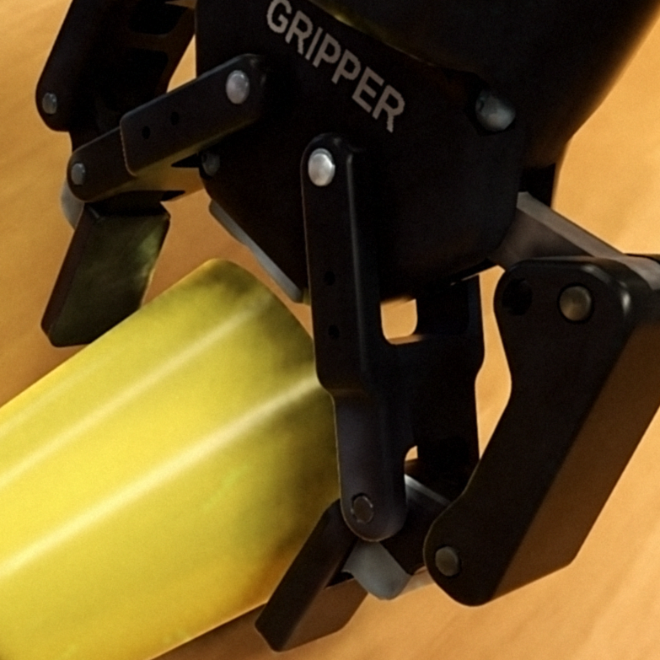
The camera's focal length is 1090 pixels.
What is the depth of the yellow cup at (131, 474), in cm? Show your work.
Physical span ≈ 6.4 cm
Endpoints: (56, 368), (233, 618)
Span in the image = √((233 - 56)² + (618 - 368)²) = 306 px
Depth = focal length · physical span / span in the image = 1090 · 6.4 / 306 = 22.8 cm
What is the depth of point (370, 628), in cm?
26.2
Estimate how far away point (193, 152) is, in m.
0.208
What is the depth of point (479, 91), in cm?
16.6
